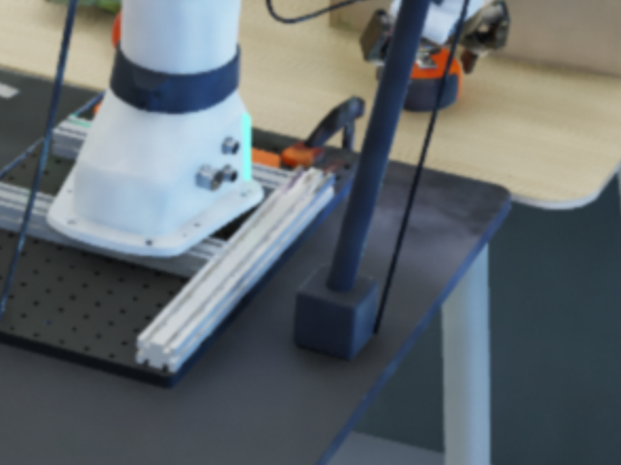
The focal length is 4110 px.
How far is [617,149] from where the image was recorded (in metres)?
4.197

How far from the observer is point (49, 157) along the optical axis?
4.028 m

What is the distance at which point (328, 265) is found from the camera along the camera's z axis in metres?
3.901

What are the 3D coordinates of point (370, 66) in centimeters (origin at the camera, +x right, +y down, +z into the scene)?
(6.3, -17.5, 432.7)

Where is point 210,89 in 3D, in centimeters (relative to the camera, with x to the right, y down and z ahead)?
(-9.4, -13.3, 384.0)

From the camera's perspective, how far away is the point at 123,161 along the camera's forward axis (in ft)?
12.535

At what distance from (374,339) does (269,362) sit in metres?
0.109

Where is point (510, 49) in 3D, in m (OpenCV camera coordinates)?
(0.212, -0.194, 4.348)

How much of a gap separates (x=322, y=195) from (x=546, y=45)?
1.547 ft

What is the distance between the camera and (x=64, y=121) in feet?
13.261

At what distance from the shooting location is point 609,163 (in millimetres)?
4169

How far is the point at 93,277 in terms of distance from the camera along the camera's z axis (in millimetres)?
3829

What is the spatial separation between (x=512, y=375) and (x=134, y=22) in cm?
178.7

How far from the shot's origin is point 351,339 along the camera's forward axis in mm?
3736

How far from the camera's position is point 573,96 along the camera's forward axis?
4294 mm
